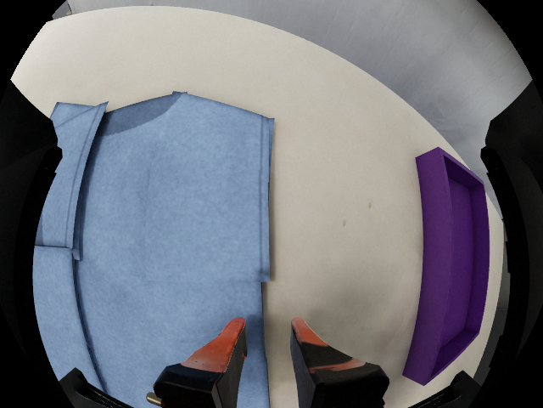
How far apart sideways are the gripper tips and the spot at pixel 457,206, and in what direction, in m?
Right: 0.293 m.
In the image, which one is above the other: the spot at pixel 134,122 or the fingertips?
The spot at pixel 134,122.
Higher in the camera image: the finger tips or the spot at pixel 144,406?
The finger tips.
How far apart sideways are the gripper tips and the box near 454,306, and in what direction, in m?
Right: 0.279 m.
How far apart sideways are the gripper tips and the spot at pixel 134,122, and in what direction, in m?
Left: 0.104 m.
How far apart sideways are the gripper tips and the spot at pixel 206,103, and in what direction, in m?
Left: 0.048 m.
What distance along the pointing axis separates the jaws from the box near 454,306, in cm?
~7.6 cm.
